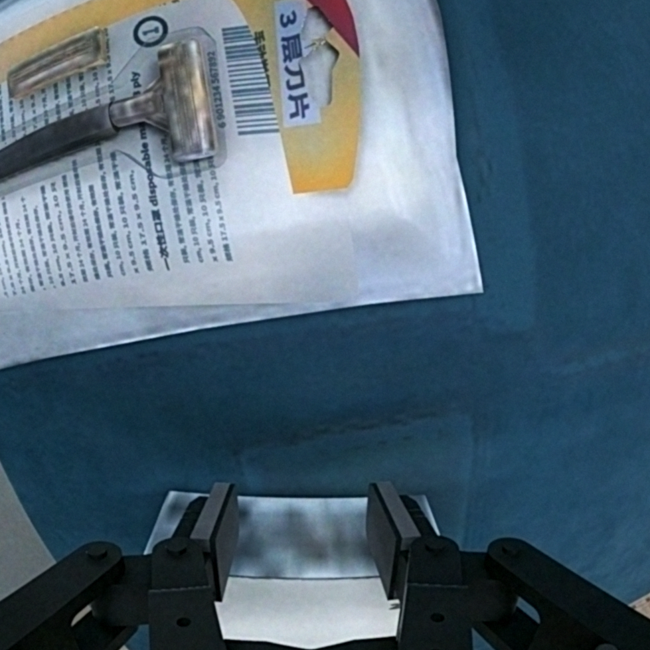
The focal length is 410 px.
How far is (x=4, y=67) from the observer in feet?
0.329

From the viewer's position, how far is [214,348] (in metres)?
0.150

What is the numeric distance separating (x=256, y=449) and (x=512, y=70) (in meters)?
0.187

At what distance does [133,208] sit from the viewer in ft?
0.409

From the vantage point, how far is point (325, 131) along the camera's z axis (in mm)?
120

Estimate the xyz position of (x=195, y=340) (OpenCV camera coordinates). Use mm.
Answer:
(-49, 6, 148)

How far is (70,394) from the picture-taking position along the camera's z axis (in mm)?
152

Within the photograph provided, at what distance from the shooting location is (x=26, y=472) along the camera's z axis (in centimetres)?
16.4

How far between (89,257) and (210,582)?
0.379ft

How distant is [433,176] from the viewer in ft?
0.438

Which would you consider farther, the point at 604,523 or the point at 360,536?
the point at 604,523

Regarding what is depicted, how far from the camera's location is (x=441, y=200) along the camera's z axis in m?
0.137

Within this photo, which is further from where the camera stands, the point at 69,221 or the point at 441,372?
the point at 441,372

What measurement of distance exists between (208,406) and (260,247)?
0.069 meters

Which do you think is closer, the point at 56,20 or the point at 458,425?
the point at 56,20

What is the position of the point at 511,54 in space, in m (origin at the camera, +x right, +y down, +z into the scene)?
(0.075, -0.104, 0.122)

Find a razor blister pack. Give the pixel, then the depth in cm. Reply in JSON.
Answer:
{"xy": [89, 127], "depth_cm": 10.2}

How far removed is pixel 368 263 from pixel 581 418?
136 mm
